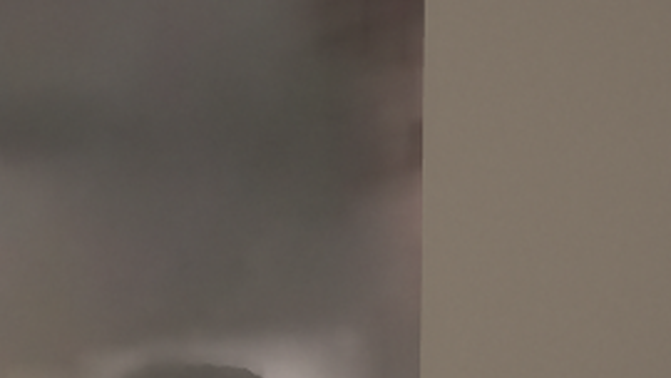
If I'm looking through this camera, how far away is the spot at pixel (214, 165)? (Unit: inches)
3.2 inches
What's the distance between the spot at pixel (393, 53) and the spot at pixel (264, 327)? (Unit: inches)
0.8 inches
The spot at pixel (393, 53) — depth? (Unit: inches)
3.2 inches
Tell me the distance from the viewpoint to the spot at pixel (170, 73). (Unit: inches)
3.1 inches
Report the point-to-point distance between the spot at pixel (214, 165) and the spot at pixel (321, 302). (Unit: inches)
0.5 inches
